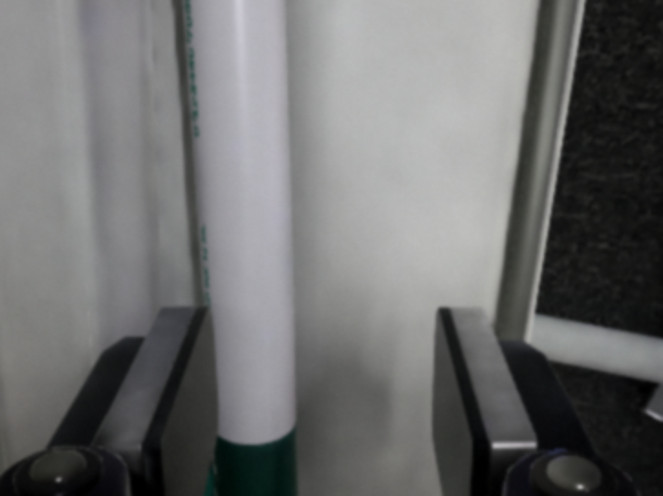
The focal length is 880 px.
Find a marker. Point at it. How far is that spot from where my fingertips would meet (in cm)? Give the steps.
Where the fingertips would meet: at (326, 363), depth ≈ 12.6 cm
Marker: at (242, 22), depth ≈ 14.2 cm
Ahead = object depth - fingertip depth = 14.2 - 12.6 = 1.6 cm
Right of the fingertips ≈ -1.4 cm
Down from the fingertips ≈ -5.4 cm
Distance = √(ahead² + right² + down²) = √(1.6² + (-1.4)² + (-5.4)²) = 5.8 cm
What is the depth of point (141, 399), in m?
0.10
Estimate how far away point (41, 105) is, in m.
0.15
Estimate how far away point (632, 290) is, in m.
0.83
